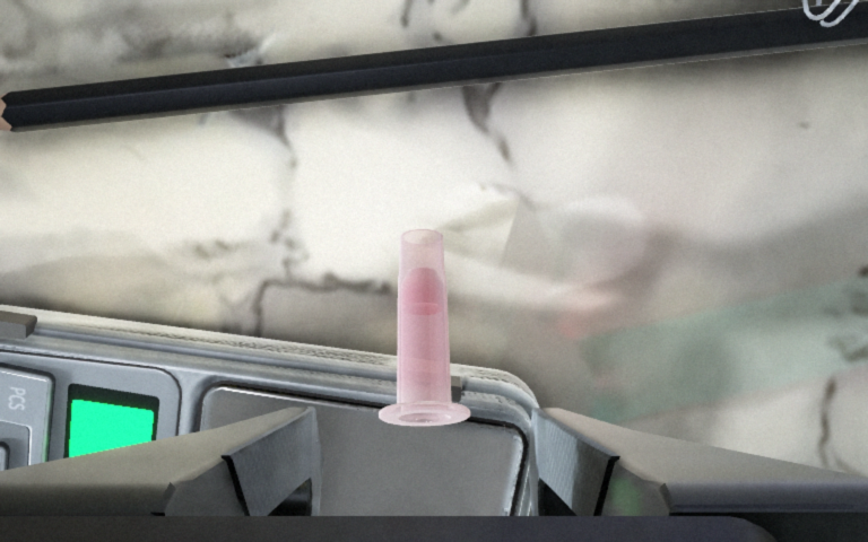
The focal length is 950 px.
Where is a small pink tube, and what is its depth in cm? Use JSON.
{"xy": [424, 272], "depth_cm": 16.4}
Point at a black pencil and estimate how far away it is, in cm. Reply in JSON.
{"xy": [712, 37], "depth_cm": 15.8}
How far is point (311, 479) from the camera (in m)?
0.143
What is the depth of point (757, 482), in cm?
8.1
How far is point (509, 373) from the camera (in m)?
0.177
